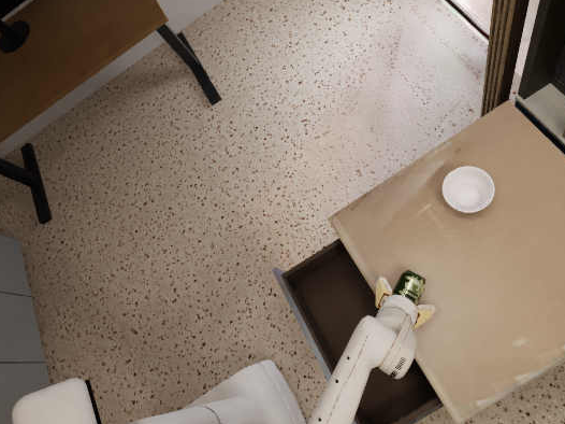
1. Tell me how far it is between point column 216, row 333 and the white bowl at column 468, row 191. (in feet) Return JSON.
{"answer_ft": 4.9}
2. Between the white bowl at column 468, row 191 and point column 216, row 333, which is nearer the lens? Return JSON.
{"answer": "white bowl at column 468, row 191"}
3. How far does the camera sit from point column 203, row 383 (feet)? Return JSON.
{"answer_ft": 7.2}
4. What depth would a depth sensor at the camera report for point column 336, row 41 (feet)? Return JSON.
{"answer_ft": 8.3}
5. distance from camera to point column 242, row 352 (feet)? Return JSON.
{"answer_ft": 7.2}
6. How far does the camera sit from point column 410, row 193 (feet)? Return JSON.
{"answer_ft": 4.1}
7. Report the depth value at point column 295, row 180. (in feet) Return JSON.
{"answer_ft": 7.7}
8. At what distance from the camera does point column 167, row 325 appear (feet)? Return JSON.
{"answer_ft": 7.7}
